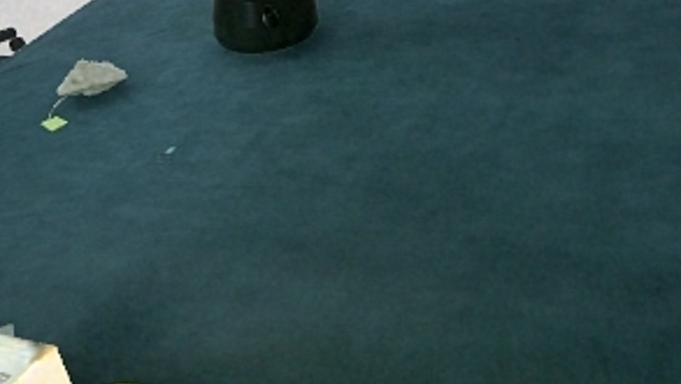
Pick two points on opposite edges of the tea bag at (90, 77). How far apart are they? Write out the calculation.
Actual size ≈ 4.9 cm
Edge pixels: (63, 81), (124, 72)
Size in the image = sqrt((124 - 63)^2 + (81 - 72)^2) = 62 px
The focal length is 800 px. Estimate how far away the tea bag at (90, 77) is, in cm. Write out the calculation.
Distance from the camera = focal length * actual size / size in the image = 800 * 4.9 / 62 = 63.2 cm
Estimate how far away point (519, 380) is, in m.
0.346
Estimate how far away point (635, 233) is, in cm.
41.4
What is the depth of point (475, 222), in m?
0.442
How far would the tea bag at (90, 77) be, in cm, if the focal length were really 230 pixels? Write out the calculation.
Distance from the camera = focal length * actual size / size in the image = 230 * 4.9 / 62 = 18.2 cm
